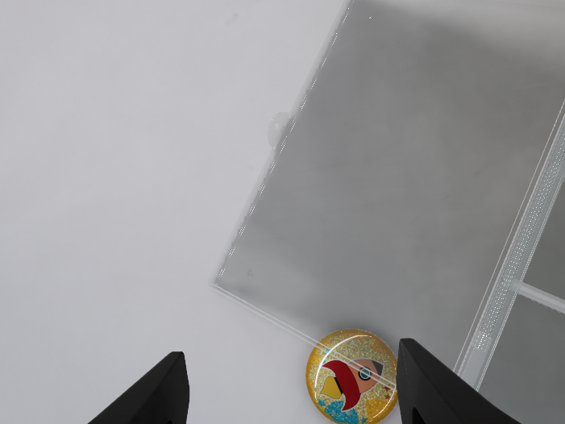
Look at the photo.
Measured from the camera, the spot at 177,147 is 0.26 m away.
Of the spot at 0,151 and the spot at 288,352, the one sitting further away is the spot at 0,151.
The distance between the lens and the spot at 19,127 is 0.27 m.
